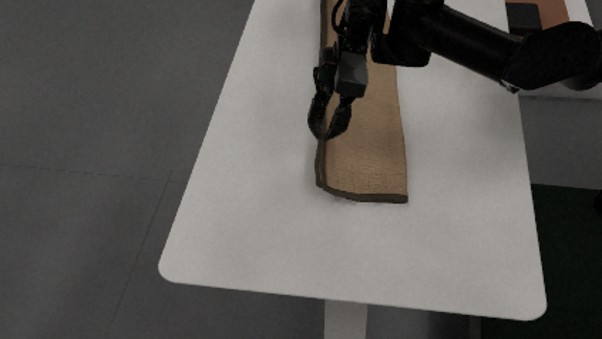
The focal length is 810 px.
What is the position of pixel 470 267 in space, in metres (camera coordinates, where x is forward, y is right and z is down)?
(1.297, 0.265, 0.153)

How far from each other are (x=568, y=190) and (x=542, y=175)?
54.7 centimetres

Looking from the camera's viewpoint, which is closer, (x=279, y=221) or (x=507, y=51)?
(x=507, y=51)

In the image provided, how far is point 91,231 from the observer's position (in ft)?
8.17

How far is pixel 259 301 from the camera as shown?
2.28 m

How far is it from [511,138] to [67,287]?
136.9 cm

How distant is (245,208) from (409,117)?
405 millimetres

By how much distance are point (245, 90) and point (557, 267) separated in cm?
84.9

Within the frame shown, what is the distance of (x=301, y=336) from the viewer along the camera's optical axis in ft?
7.16

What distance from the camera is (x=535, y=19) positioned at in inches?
123.46

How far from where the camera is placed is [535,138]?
2.82 metres

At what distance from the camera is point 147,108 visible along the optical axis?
297.6cm

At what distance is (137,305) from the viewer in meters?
2.27

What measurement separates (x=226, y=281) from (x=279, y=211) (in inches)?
7.00

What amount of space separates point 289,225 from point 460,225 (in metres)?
0.28

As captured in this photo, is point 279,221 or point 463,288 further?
point 279,221

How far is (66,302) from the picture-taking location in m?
2.27

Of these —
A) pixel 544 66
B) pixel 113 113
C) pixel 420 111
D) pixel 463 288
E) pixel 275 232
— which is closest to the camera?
pixel 544 66

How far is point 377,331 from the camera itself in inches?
86.52

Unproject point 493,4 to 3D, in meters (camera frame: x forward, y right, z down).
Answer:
(1.951, 0.459, -0.393)

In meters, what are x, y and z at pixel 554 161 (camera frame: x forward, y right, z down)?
(2.730, 0.837, -0.027)

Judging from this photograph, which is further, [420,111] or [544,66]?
[420,111]

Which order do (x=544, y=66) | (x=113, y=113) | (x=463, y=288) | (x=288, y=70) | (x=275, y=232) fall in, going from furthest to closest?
(x=113, y=113)
(x=288, y=70)
(x=275, y=232)
(x=463, y=288)
(x=544, y=66)
